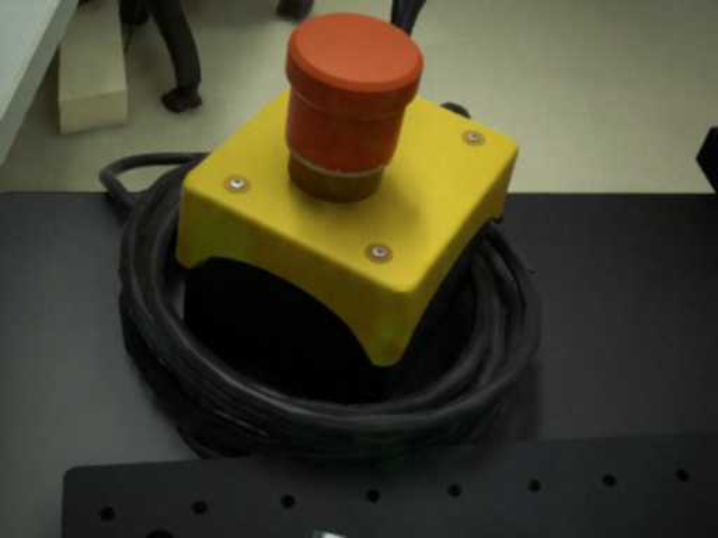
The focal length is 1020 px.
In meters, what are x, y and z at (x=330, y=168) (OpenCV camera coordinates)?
(-0.008, -0.029, 0.299)

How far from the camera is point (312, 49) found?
283mm

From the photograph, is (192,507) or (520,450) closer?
(192,507)

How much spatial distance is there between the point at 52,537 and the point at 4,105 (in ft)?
1.175

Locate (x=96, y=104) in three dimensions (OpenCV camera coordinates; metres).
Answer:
(-0.421, -0.264, 1.630)

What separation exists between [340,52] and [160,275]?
99 mm

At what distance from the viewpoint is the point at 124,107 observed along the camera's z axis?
1.660m

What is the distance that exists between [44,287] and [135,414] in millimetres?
64

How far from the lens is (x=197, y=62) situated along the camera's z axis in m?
1.698

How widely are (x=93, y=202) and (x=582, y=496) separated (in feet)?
0.689

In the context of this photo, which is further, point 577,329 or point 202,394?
point 577,329

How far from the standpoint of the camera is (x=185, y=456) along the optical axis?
0.316 meters

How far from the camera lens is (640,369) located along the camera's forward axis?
0.372m

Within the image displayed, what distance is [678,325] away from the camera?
1.284 feet

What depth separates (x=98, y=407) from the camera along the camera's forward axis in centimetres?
32.4

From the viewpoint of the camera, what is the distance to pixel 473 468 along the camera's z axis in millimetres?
314

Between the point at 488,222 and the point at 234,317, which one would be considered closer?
the point at 234,317
